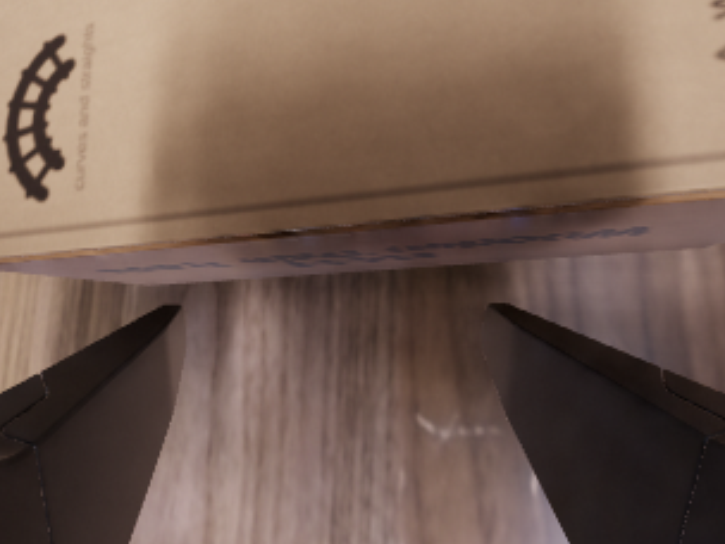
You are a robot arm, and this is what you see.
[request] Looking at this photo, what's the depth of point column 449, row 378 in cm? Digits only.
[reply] 13.9
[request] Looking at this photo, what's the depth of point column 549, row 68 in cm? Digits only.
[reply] 7.2
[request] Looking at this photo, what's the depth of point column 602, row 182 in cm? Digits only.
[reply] 7.0
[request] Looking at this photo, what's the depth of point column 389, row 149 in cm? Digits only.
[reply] 7.6
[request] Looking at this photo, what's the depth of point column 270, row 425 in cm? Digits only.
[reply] 14.7
